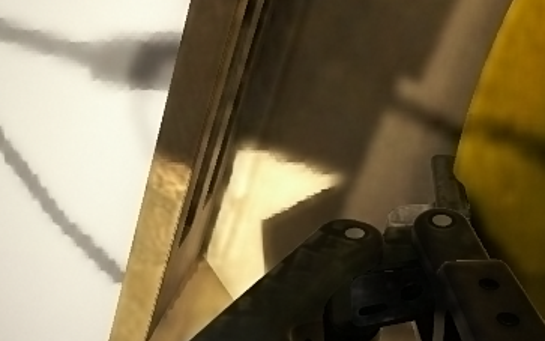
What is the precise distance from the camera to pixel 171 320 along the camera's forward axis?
0.544 feet

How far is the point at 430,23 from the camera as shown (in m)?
0.151

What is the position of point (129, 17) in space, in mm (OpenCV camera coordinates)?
(-39, -43, 173)

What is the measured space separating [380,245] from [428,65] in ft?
0.208

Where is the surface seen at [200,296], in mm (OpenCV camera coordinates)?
(-22, 39, 183)

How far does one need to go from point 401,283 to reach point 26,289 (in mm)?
155

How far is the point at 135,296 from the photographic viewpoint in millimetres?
143

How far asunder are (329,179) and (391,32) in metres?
0.047

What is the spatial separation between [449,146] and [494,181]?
3.5 centimetres

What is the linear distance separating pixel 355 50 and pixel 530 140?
56 mm

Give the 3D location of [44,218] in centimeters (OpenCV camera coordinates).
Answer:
(-7.5, 1.6, 20.7)

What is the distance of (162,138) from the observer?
0.125 meters

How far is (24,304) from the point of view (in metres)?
0.224

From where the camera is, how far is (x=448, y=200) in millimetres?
132

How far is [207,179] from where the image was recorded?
0.505ft

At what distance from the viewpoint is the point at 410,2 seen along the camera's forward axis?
15.0 cm

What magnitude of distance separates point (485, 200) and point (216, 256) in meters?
0.093

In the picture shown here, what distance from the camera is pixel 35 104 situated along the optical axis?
0.622ft
